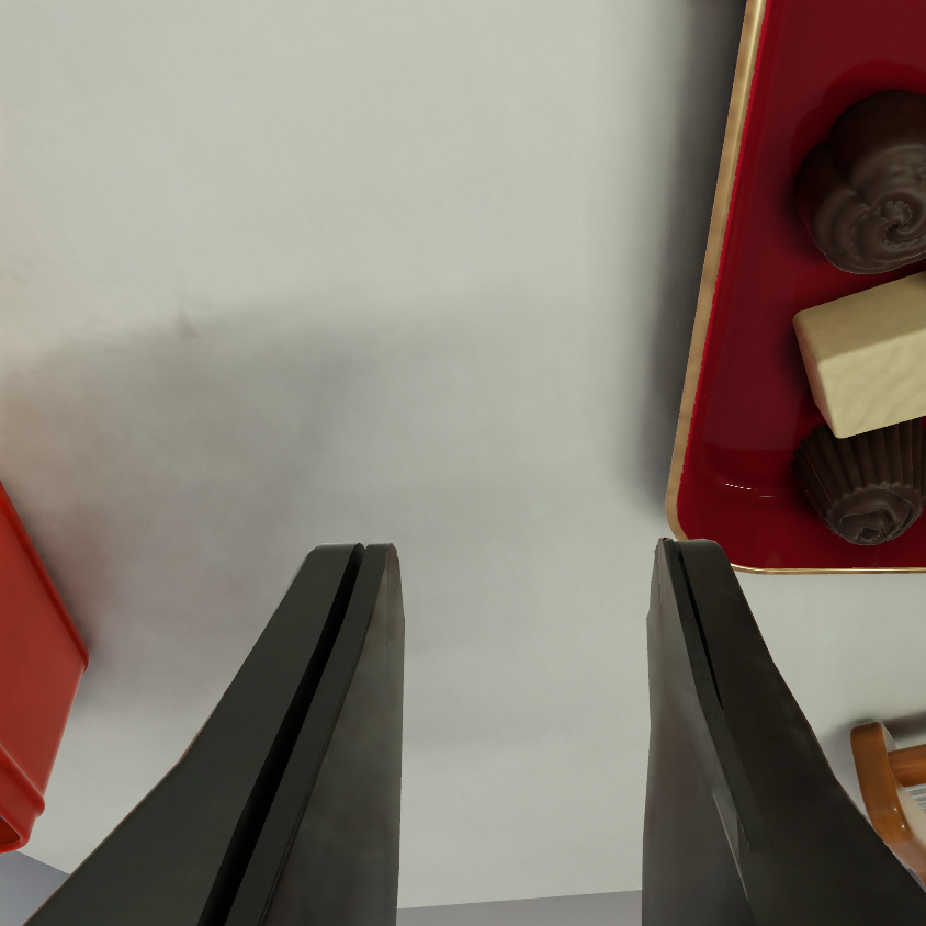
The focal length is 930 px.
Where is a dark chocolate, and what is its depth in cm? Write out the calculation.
Location: (845, 192)
Opposite edges: (851, 105), (924, 258)
Apparent size = √((924 - 851)² + (258 - 105)²) = 170 px
True size ≈ 2.8 cm
Distance = focal length · true size / apparent size = 930 · 2.8 / 170 = 15.3 cm
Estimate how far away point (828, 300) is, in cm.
18.3
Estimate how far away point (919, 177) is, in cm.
14.5
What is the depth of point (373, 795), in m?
0.075
